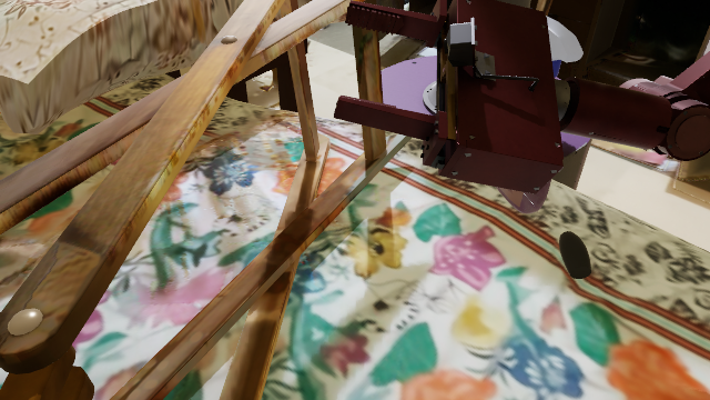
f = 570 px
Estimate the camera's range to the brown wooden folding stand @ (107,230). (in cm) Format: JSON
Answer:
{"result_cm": 31.0}
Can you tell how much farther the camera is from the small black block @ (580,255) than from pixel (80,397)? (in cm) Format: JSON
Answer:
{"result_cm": 39.4}
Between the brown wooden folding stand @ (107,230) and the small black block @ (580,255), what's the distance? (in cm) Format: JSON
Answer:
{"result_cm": 54.9}
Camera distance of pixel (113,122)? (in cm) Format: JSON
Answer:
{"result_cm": 44.3}
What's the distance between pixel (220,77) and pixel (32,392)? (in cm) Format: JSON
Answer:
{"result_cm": 27.8}
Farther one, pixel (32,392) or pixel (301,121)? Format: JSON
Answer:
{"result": "pixel (301,121)"}
